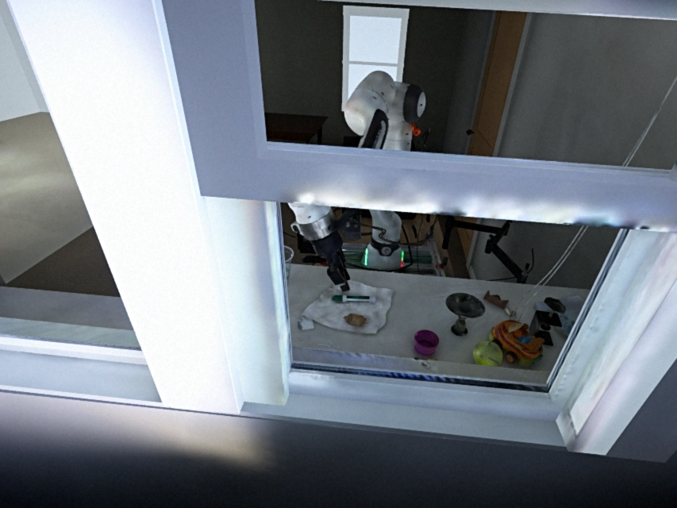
Checking: how far is the point at (290, 407) from my camera right now (inches)?
Answer:
25.8
Is the orange toy car at (514, 332) set back farther from the camera than the point at (432, 450)?
Answer:
yes
i need the depth for the point at (25, 463)
Measure in inches.
Answer:
33.7
depth from camera for the point at (37, 309)
Measure in inches.
Answer:
51.4
Check which of the point at (565, 45) and the point at (490, 477) is farther from the camera.
Answer:
point at (565, 45)
If I'm looking through this camera, how far away is the point at (553, 100) (inches)?
Answer:
67.3
How far is the point at (25, 463) away from the orange toy car at (514, 332) (inches)?
Answer:
45.6
